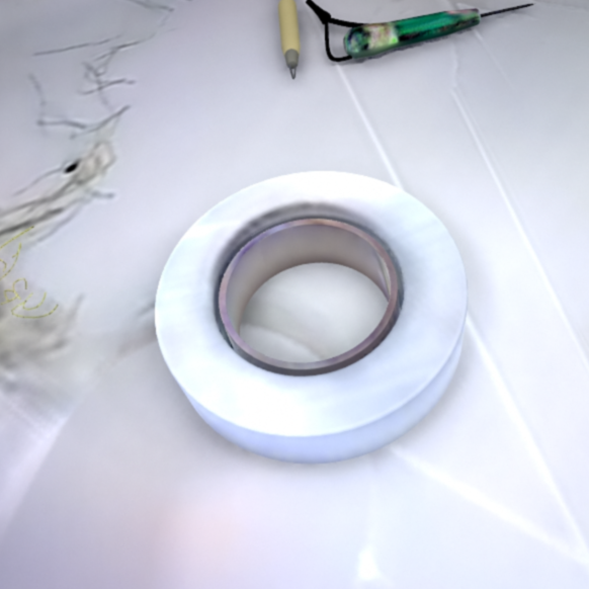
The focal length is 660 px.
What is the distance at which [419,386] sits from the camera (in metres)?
0.267

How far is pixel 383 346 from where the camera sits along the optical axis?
11.05 inches

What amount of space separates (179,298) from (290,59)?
0.663 feet

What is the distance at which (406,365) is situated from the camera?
0.897 ft

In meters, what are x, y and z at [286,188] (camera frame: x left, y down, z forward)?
(0.004, -0.054, 0.336)

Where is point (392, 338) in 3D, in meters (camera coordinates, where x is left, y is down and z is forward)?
(-0.042, 0.019, 0.282)

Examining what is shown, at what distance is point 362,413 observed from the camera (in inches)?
10.40

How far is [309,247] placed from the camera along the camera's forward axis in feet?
1.114

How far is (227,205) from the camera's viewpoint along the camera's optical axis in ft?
1.098

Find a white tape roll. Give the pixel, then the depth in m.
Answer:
(248, 382), 0.280 m

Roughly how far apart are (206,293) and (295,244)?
5.6 cm

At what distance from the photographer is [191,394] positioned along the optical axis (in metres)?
0.279

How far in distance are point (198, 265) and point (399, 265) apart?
95 millimetres

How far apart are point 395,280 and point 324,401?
6.6 cm

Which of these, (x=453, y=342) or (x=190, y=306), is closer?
(x=453, y=342)

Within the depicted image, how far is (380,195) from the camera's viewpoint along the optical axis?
325 mm

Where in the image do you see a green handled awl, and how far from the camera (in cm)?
(373, 38), 41.9 cm

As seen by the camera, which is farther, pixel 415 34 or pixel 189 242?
pixel 415 34
